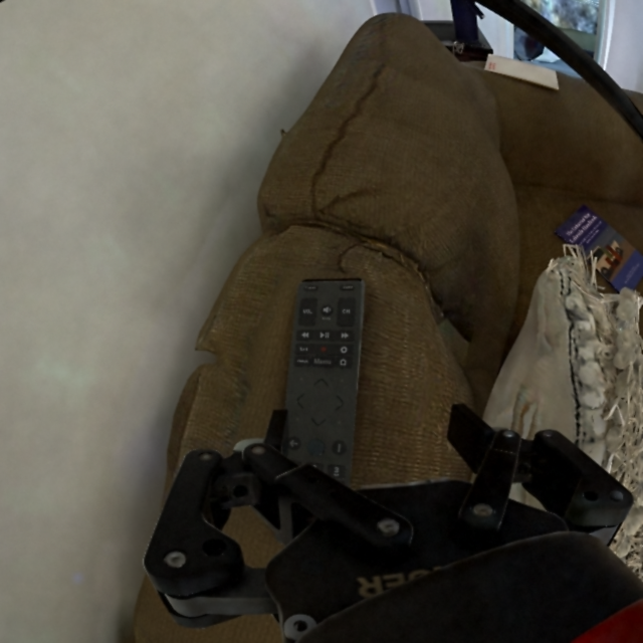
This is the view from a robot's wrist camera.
From the viewpoint of this photo, the dark blue water bottle located at (465,15) is 61.7 cm away.
The scene depth at the couch located at (423,131) is 30.0 cm.
Looking through the camera, the surface at (451,241) is about 29.8 cm away.
The surface at (634,454) lies at roughly 11.8 cm from the camera.
